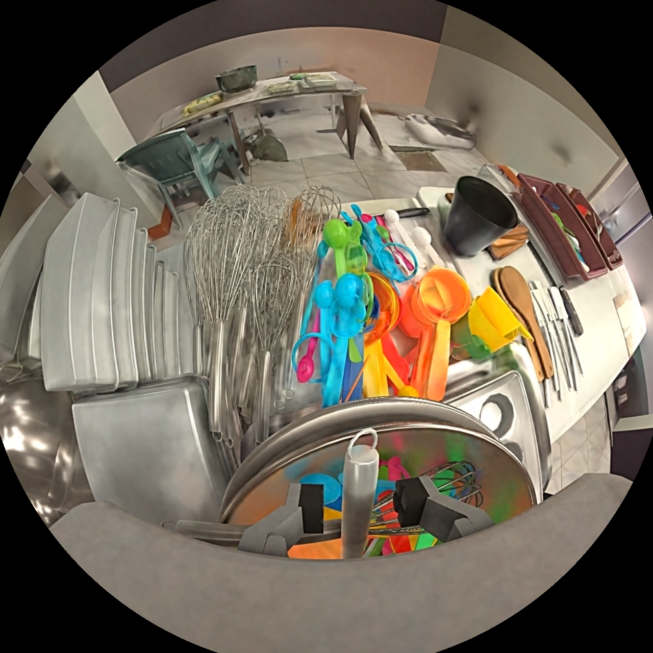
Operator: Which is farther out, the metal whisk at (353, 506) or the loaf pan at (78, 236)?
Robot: the loaf pan
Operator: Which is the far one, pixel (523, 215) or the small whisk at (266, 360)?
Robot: pixel (523, 215)
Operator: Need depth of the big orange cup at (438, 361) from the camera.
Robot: 24.0 cm
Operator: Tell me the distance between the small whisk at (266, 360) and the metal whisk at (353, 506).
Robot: 18.2 cm
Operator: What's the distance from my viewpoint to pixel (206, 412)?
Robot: 21.8 cm
